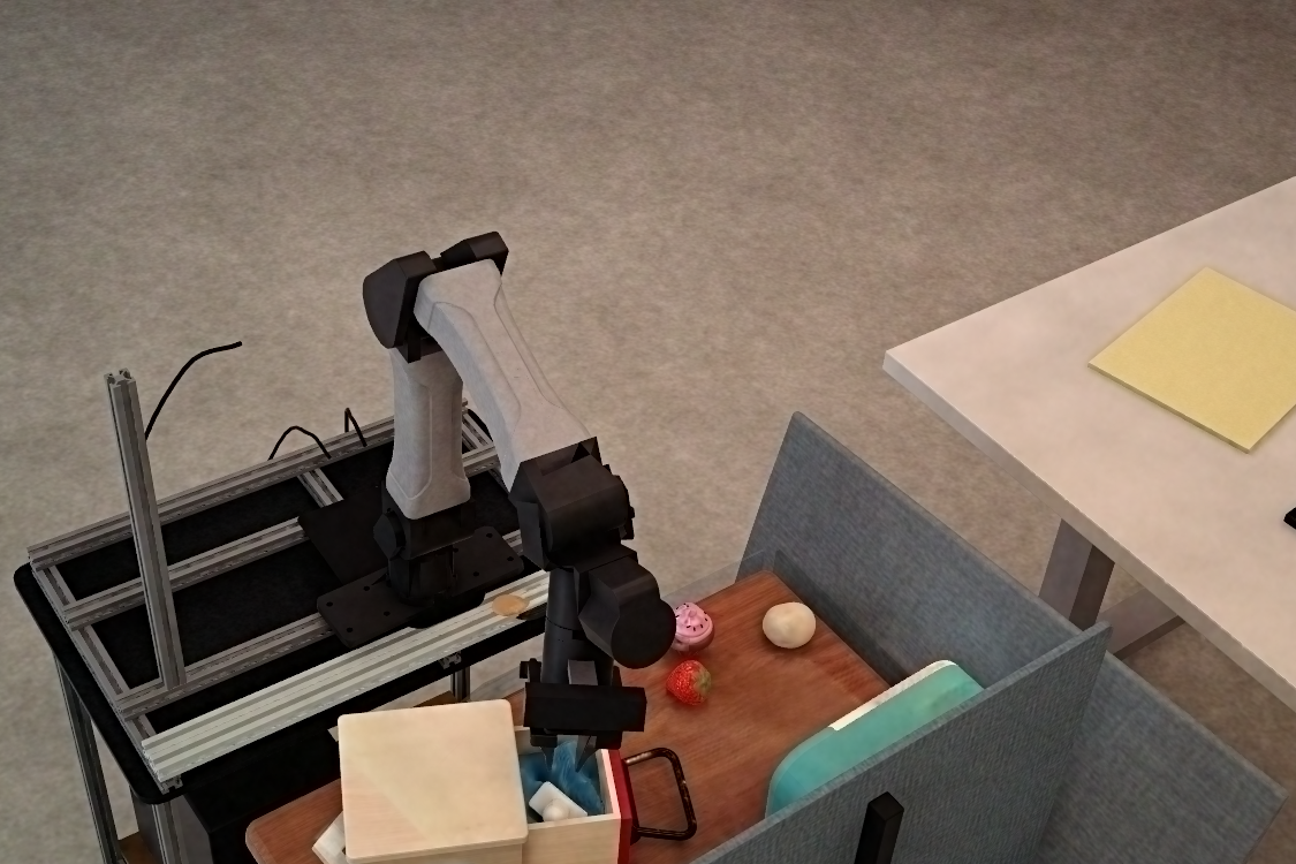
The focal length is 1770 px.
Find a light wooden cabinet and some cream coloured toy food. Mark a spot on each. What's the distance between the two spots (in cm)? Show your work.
Light wooden cabinet: pixel (423, 851), depth ~ 142.5 cm
Cream coloured toy food: pixel (795, 624), depth ~ 173.7 cm
Difference across the image ~ 34.6 cm
Depth difference = 173.7 - 142.5 = 31.2 cm
Total distance = sqrt(difference across the image**2 + depth difference**2) = sqrt(34.6**2 + 31.2**2) = 46.6 cm
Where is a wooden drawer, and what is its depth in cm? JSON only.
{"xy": [588, 846], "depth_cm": 149.9}
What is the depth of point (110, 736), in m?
1.64
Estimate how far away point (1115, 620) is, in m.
2.71
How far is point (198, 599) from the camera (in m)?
1.78
